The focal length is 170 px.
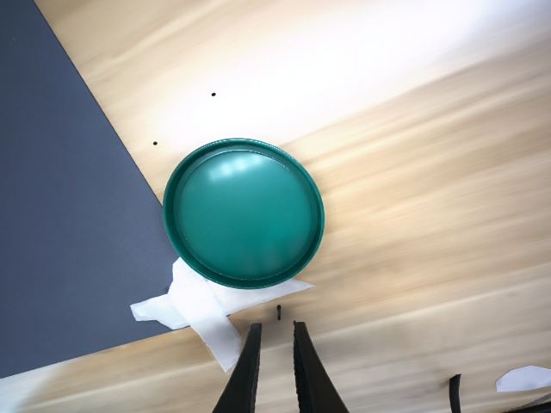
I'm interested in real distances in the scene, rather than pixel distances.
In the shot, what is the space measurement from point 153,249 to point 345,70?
14.4 centimetres

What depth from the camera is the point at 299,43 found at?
7.5 centimetres

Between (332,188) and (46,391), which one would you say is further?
(46,391)

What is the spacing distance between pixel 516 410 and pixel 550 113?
0.828ft

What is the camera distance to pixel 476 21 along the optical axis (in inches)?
2.80

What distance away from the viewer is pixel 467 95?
0.261 ft

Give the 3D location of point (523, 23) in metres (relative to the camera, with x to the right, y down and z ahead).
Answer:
(0.103, -0.076, 0.071)

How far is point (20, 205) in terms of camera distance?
0.329 feet

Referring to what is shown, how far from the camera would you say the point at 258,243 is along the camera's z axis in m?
0.10

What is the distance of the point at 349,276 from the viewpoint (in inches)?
4.44

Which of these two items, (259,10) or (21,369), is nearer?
(259,10)

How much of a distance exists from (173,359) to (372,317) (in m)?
0.16

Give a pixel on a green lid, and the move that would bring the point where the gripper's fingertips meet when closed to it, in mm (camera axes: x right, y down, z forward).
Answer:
(244, 231), offset (-19, -65, -8)

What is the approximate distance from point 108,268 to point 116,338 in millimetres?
67

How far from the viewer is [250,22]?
7.3 cm

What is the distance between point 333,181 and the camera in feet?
0.31

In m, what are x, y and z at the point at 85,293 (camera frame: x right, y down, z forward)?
(-0.134, 0.061, 0.121)

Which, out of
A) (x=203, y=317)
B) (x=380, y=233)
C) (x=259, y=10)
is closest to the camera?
(x=259, y=10)
